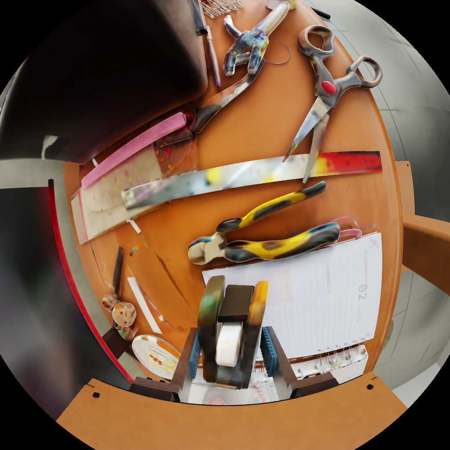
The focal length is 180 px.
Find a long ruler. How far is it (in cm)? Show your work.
Pixel: (183, 187)
Opposite edges: (214, 167), (218, 190)
Apparent size = √((218 − 214)² + (190 − 167)²) = 23 px
True size ≈ 2.5 cm
Distance from the camera = focal length × true size ÷ apparent size = 180 × 2.5 ÷ 23 = 19.6 cm
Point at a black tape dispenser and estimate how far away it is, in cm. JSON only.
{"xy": [227, 353], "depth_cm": 9.9}
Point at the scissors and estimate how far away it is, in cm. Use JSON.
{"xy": [330, 89], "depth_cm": 12.7}
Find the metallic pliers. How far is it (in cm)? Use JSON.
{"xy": [231, 57], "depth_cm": 14.3}
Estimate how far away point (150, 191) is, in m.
0.199
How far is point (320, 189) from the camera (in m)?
0.150
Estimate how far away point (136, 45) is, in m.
0.069
